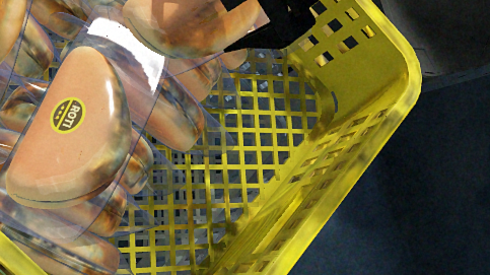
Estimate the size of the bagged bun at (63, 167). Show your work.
Physical span ≈ 17.1 cm
Edges: (27, 234), (127, 55)
Span in pixels = √((127 − 27)² + (234 − 55)²) = 205 px
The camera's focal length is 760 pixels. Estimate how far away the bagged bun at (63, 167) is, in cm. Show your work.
Distance = focal length × physical span ÷ span in pixels = 760 × 17.1 ÷ 205 = 63.4 cm
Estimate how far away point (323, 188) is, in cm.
73.7
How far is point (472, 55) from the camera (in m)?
1.052
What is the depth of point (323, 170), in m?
0.796
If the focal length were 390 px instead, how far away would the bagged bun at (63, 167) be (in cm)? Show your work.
Distance = focal length × physical span ÷ span in pixels = 390 × 17.1 ÷ 205 = 32.5 cm
